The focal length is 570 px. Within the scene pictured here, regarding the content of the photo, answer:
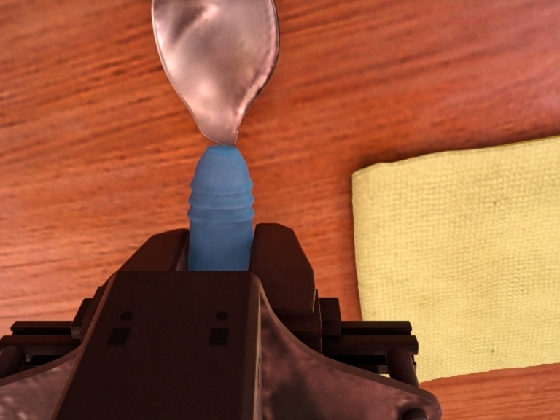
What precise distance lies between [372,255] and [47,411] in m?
0.130

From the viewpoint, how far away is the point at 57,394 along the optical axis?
4.66 inches

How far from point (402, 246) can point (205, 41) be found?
109 millimetres

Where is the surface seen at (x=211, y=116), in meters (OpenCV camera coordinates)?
(-0.019, -0.026, 0.158)

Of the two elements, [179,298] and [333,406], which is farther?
[333,406]

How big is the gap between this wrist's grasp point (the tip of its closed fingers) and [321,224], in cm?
5.3

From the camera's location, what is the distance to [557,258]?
0.714ft

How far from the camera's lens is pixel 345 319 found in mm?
243

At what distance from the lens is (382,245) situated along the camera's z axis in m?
0.214

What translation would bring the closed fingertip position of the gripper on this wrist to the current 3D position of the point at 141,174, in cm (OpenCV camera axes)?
(-3.3, -2.6, 2.9)

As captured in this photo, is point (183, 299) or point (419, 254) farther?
point (419, 254)

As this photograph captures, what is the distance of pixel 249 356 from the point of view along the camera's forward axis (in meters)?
0.088

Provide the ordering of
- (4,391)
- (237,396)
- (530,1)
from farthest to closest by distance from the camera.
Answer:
1. (530,1)
2. (4,391)
3. (237,396)

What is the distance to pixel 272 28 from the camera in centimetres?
14.6

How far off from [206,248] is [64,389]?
0.082 m

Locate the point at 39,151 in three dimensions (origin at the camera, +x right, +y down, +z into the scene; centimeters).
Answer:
(-8.7, -2.1, 20.4)

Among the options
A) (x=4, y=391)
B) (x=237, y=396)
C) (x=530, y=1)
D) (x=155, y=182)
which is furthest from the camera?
(x=155, y=182)

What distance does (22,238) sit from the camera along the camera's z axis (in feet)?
0.732

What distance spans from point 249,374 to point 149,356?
0.016 m

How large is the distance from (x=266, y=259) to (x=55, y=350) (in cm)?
5.6

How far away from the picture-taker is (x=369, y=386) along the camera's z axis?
117 millimetres

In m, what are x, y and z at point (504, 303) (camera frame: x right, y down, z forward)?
(0.091, 0.038, 0.229)

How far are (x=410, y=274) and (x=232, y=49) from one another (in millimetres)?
116

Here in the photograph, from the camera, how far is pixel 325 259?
0.746ft

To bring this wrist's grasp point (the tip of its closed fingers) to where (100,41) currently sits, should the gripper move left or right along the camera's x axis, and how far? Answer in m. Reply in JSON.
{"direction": "left", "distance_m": 0.041}

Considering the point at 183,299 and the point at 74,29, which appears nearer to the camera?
the point at 183,299

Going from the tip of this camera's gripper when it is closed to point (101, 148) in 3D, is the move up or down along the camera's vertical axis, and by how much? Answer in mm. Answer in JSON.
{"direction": "up", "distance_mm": 35}
